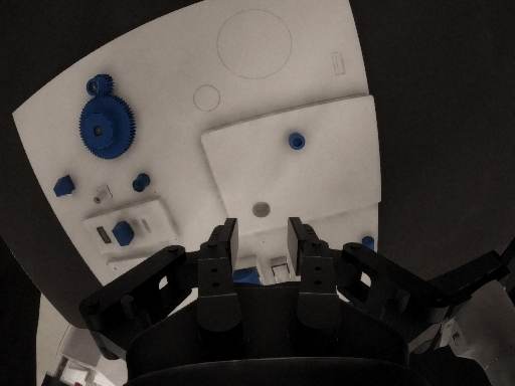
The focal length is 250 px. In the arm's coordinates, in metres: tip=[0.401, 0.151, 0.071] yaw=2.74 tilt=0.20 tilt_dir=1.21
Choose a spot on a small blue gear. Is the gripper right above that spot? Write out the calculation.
Small blue gear: at (102, 83)
Where the gripper would land: (260, 187)
Offset right in the picture ≈ -0.137 m
Offset up in the picture ≈ 0.103 m
Picture right, in the arm's axes = (cos(yaw), sin(yaw)) = (cos(2.74), sin(2.74)) = (-0.920, 0.391)
Picture up, in the arm's axes = (-sin(yaw), cos(yaw)) = (-0.391, -0.920)
Move = offset right · picture right + offset up · picture up = -0.137 · (-0.920, 0.391) + 0.103 · (-0.391, -0.920) = (0.086, -0.148) m
Goal = tip + move = (0.401, 0.151) + (0.086, -0.148) = (0.487, 0.003) m
Distance to move = √(0.086² + (-0.148)²) = 0.171 m
Lined up (within 0.02 m)? 0.171 ≥ 0.02, so no
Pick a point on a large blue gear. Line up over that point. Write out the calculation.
Large blue gear: at (118, 114)
Where the gripper would land: (260, 187)
Offset right in the picture ≈ -0.126 m
Offset up in the picture ≈ 0.072 m
Picture right, in the arm's axes = (cos(yaw), sin(yaw)) = (cos(2.74), sin(2.74)) = (-0.920, 0.391)
Picture up, in the arm's axes = (-sin(yaw), cos(yaw)) = (-0.391, -0.920)
Move = offset right · picture right + offset up · picture up = -0.126 · (-0.920, 0.391) + 0.072 · (-0.391, -0.920) = (0.088, -0.116) m
Goal = tip + move = (0.401, 0.151) + (0.088, -0.116) = (0.489, 0.035) m
Distance to move = √(0.088² + (-0.116)²) = 0.146 m
Lined up before moving (within 0.02 m)? 0.146 ≥ 0.02, so no
